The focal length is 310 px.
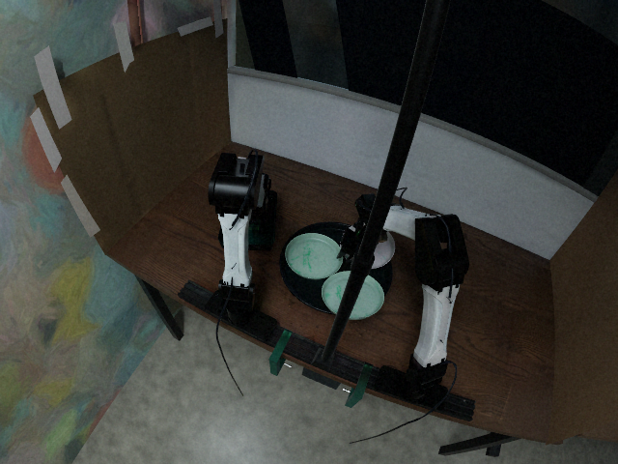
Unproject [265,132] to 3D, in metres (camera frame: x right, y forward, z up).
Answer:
(-0.197, 1.333, 0.444)

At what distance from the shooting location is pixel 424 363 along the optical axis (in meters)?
0.593

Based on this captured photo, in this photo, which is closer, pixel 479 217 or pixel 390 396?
pixel 390 396

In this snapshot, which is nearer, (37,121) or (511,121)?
(37,121)

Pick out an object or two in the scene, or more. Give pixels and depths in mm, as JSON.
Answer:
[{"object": "round plate", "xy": [316, 247], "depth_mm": 1027}]

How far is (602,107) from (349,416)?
1667 mm

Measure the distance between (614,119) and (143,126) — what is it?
64.43 inches

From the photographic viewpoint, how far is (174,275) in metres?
0.903

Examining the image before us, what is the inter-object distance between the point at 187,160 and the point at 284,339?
83.5 centimetres

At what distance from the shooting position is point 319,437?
4.006ft

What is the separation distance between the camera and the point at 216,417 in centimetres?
123.6

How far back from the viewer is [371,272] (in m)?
0.984

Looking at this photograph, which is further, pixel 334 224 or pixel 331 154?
pixel 331 154

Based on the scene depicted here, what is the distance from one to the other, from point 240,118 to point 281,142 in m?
0.226

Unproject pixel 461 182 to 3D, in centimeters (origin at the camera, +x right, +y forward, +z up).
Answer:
(58.8, 109.1, 19.2)

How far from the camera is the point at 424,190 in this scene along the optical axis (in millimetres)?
1192

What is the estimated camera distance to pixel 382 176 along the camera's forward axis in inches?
13.17

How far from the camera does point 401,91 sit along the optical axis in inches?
39.32
